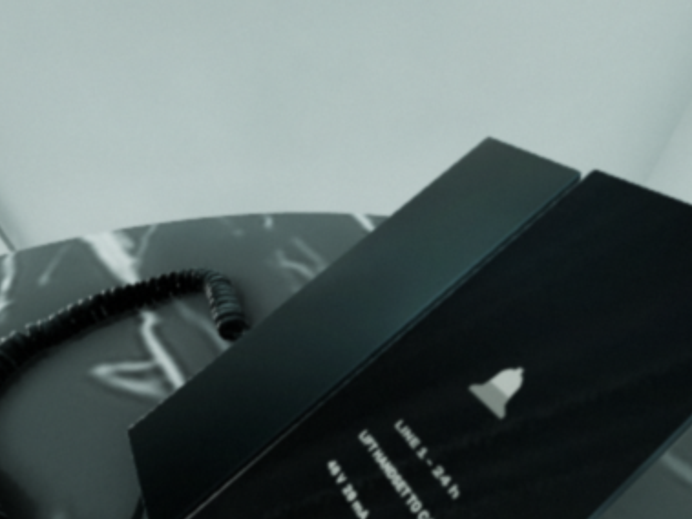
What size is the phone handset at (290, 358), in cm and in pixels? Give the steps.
True size ≈ 18.9 cm
Opposite edges: (140, 490), (529, 151)
Size in pixels = √((529 - 140)² + (490 - 151)²) = 516 px
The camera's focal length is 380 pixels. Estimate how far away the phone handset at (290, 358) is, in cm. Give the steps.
Distance = focal length × true size / size in pixels = 380 × 18.9 / 516 = 13.9 cm
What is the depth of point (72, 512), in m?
0.15
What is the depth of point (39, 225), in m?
0.51
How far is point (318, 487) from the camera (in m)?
0.11
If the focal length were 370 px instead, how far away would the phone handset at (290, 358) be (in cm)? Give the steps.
Distance = focal length × true size / size in pixels = 370 × 18.9 / 516 = 13.6 cm
